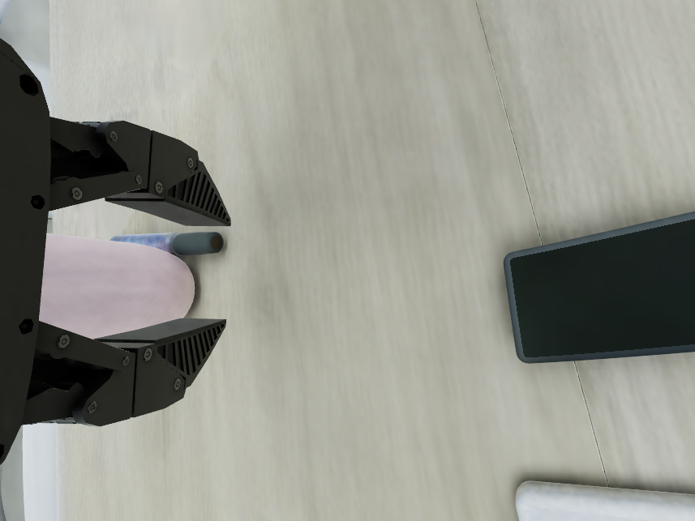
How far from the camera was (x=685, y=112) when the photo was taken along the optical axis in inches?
5.04

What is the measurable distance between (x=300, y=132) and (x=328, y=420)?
0.18 metres

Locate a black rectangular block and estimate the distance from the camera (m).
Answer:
(607,313), 0.112 m

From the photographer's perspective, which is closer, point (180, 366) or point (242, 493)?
point (180, 366)

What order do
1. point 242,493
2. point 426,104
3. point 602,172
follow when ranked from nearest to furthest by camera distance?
point 602,172
point 426,104
point 242,493

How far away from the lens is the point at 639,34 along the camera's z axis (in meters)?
0.14

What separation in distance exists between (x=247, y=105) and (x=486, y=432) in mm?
260

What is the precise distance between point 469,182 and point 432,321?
0.241ft

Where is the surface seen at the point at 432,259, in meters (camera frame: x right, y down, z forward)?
(0.045, -0.001, 0.177)

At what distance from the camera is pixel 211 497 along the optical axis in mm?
253

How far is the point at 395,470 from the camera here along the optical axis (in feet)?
0.60

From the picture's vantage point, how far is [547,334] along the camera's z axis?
121 millimetres

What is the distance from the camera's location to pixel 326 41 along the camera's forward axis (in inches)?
8.61

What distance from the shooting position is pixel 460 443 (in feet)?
0.55

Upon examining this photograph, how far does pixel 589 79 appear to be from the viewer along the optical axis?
0.473ft

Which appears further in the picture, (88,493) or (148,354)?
(88,493)

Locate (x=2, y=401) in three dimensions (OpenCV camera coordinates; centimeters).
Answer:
(-6.2, 2.5, 6.3)

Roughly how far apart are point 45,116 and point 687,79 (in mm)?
208
